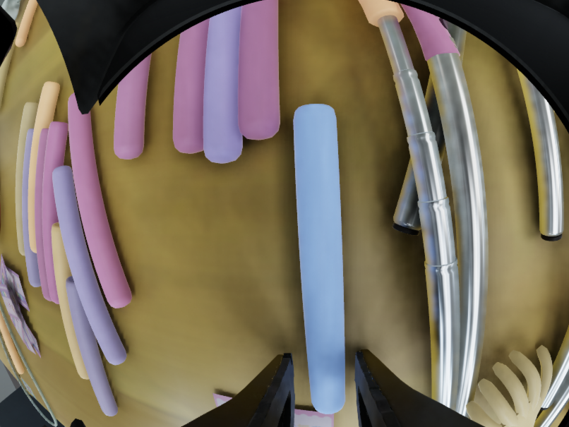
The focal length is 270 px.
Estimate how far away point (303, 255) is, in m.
0.077
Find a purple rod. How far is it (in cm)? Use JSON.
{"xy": [77, 243], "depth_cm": 9.5}
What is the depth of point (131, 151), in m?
0.084
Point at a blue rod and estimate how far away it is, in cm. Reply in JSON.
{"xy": [313, 157], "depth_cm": 7.2}
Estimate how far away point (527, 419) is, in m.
0.068
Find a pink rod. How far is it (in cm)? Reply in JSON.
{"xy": [80, 127], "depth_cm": 8.6}
